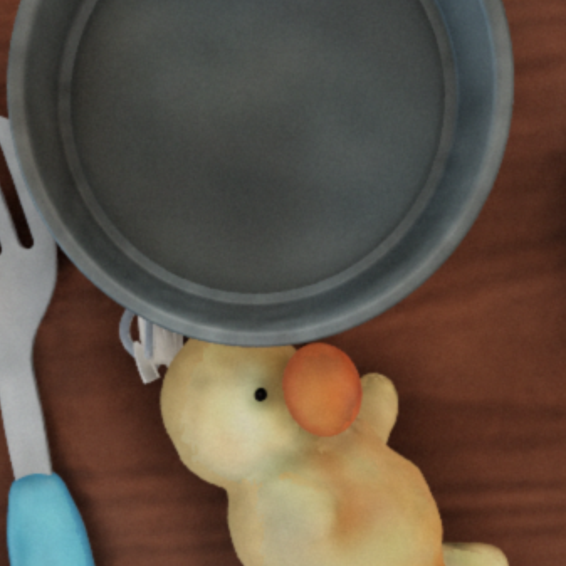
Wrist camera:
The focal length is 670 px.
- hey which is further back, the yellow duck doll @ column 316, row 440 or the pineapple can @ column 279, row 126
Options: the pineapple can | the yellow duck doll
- the yellow duck doll
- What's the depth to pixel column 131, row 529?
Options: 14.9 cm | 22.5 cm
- 14.9 cm
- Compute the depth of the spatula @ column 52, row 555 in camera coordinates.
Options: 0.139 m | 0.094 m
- 0.139 m
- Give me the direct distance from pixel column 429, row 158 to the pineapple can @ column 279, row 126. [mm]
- 21 mm
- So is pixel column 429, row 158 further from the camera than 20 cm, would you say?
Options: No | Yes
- No
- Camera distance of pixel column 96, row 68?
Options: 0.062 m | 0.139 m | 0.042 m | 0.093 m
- 0.093 m
